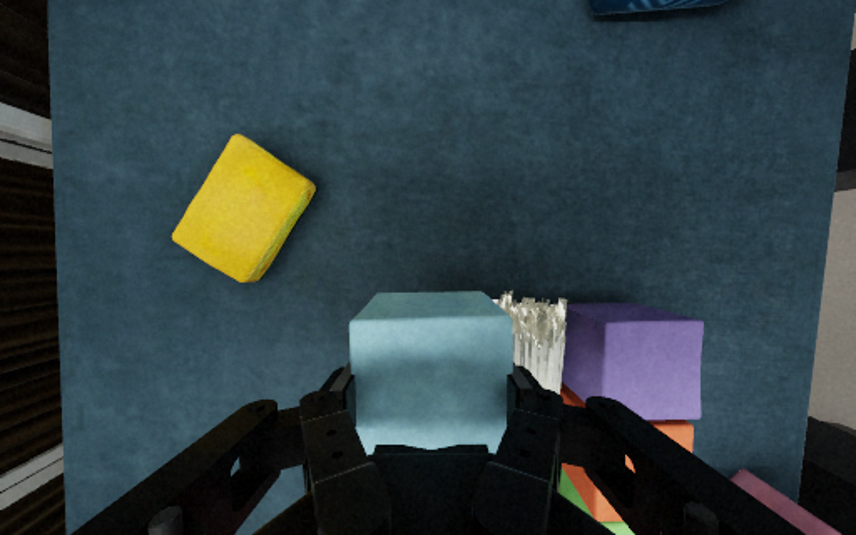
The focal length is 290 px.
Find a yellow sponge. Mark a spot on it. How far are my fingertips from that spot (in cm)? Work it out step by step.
Where the fingertips would meet: at (430, 376), depth ≈ 14.6 cm
Yellow sponge: at (234, 239), depth ≈ 22.8 cm
Ahead = object depth − fingertip depth = 22.8 − 14.6 = 8.2 cm
Right of the fingertips ≈ -15.3 cm
Down from the fingertips ≈ -7.6 cm
Total distance = √(ahead² + right² + down²) = √(8.2² + (-15.3)² + (-7.6)²) = 18.9 cm
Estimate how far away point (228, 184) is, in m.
0.226
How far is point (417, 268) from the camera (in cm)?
26.4
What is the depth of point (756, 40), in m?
0.257
